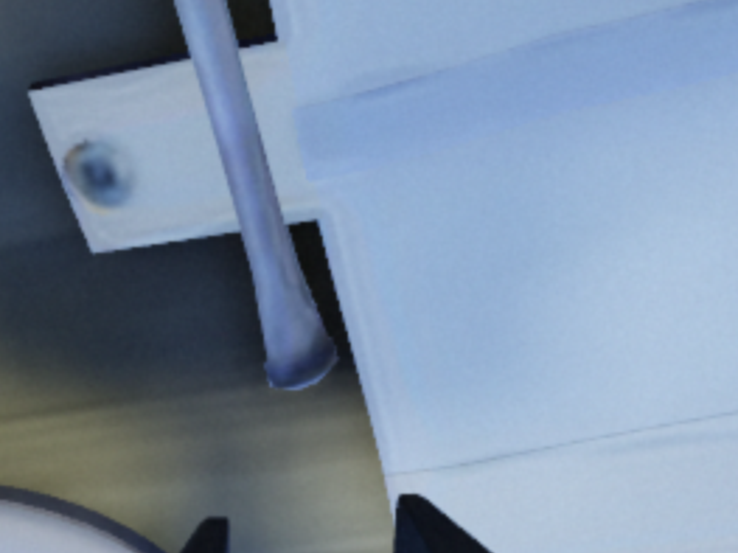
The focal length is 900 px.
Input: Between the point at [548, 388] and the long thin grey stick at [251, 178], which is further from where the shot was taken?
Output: the point at [548, 388]
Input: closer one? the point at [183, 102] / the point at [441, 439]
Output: the point at [183, 102]
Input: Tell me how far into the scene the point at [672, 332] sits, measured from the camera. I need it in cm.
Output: around 16.7 cm
